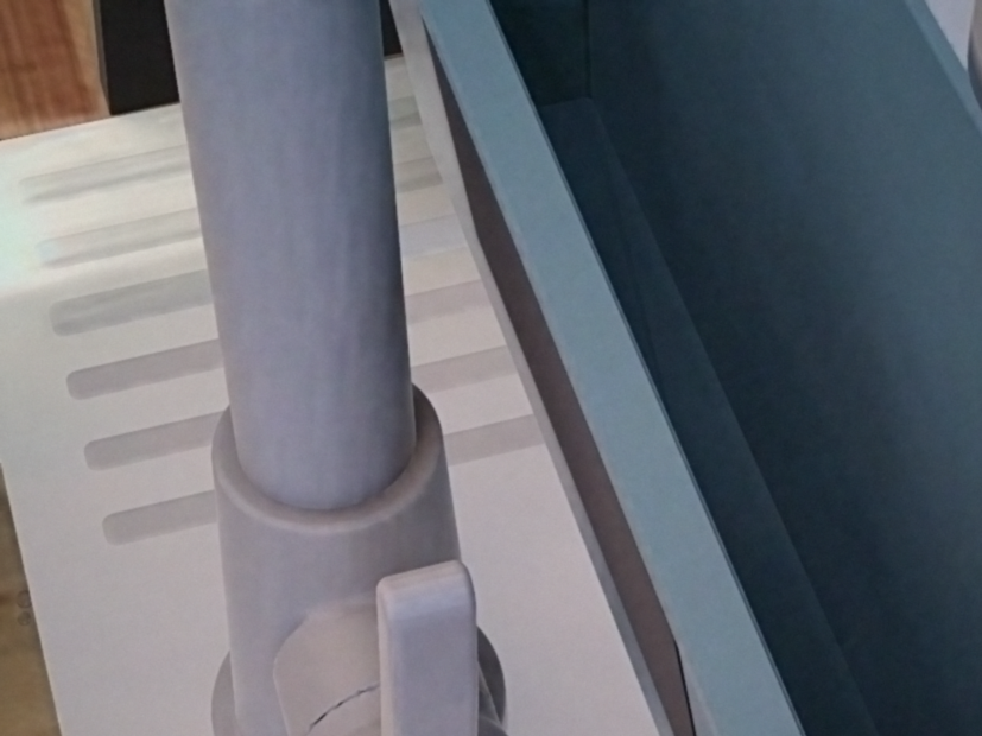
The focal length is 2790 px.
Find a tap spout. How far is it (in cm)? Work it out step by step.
Position in the image: (302, 310)
Endpoints: (205, 258), (398, 241)
Size in the image = sqrt((398 - 205)**2 + (258 - 241)**2) = 194 px
Real size ~ 2.6 cm
Distance = focal length * real size / size in the image = 2790 * 2.6 / 194 = 37.4 cm
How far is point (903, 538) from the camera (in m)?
0.378
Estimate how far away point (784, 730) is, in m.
0.260
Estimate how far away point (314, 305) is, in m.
0.378
